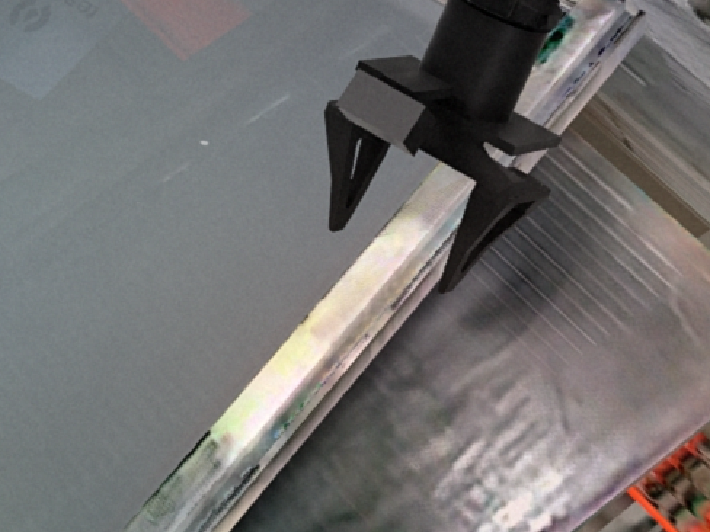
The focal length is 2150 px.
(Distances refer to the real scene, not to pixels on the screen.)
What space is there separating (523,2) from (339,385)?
0.769ft

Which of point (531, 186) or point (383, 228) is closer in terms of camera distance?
point (531, 186)

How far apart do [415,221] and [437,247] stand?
0.065ft

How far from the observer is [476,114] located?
1150mm

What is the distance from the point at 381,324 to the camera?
1.204m

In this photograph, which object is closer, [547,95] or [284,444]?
[284,444]

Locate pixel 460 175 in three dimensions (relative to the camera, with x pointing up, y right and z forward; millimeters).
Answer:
(53, 61, 1253)

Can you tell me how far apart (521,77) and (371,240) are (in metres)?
0.141

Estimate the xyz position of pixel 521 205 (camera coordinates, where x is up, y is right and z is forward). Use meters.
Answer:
(0.033, 0.092, 1.182)

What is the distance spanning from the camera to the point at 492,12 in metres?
1.126

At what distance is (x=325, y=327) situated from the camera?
120.1cm

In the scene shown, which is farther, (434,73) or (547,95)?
(547,95)

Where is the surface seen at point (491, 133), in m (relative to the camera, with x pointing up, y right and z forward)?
(0.070, 0.072, 1.135)

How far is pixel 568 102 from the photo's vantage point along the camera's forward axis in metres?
1.282

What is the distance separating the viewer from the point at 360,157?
1221 millimetres

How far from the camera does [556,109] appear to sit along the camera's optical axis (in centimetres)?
127.9

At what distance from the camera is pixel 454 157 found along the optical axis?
1148 mm

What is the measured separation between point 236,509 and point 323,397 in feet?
0.261

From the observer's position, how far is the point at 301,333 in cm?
119.9

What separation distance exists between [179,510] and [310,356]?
116mm

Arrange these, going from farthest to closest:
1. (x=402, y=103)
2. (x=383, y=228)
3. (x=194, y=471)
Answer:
(x=383, y=228) → (x=194, y=471) → (x=402, y=103)

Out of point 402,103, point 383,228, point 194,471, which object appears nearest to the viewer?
point 402,103

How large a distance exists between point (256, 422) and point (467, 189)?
0.195 meters
